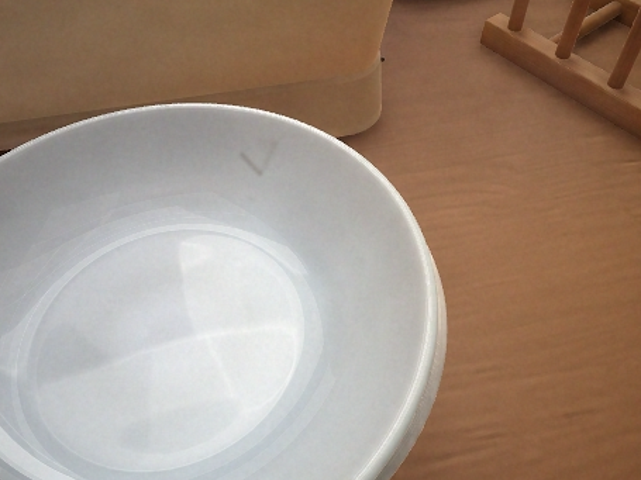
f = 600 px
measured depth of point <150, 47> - 279 millimetres
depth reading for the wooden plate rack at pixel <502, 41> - 403 millimetres
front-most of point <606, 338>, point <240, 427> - Point <240, 427>
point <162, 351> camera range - 171 millimetres
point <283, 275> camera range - 187 millimetres
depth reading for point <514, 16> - 390 millimetres
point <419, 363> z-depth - 138 millimetres
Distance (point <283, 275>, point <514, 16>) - 292 millimetres
